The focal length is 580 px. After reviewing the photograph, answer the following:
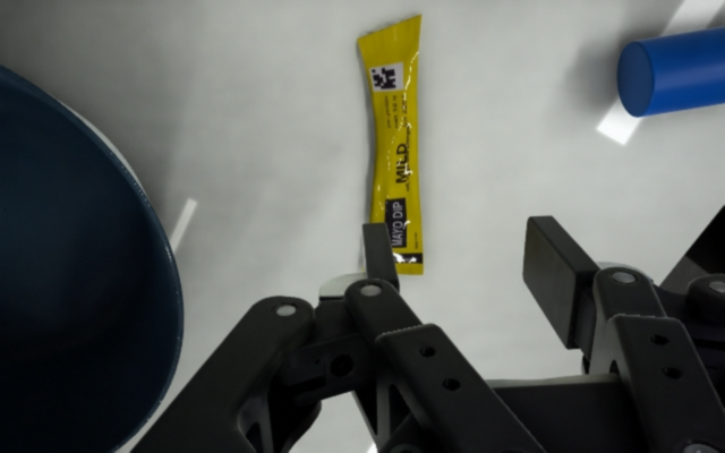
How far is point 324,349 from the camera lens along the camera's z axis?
0.395 feet

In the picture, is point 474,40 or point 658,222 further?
point 658,222

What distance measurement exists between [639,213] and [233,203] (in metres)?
0.186

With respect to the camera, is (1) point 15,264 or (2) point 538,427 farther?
(1) point 15,264

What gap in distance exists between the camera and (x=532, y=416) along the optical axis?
9.3cm

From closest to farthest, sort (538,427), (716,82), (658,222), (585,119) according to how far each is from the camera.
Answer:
(538,427) → (716,82) → (585,119) → (658,222)

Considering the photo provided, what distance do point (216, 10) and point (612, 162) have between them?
0.588ft

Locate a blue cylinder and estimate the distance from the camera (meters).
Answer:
[691, 79], 0.214 meters

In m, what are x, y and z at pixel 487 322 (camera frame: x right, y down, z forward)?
(0.062, 0.047, 0.287)

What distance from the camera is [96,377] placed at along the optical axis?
249mm

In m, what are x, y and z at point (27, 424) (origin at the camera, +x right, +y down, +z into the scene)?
(-0.141, 0.083, 0.243)

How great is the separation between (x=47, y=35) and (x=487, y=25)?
172 millimetres

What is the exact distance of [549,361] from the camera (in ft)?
0.982

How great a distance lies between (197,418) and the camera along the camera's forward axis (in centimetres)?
9.1

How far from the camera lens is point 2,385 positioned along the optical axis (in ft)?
0.839

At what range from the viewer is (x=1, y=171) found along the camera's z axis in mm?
237

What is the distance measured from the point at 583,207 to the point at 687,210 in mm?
49

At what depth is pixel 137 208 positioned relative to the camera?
0.243 m
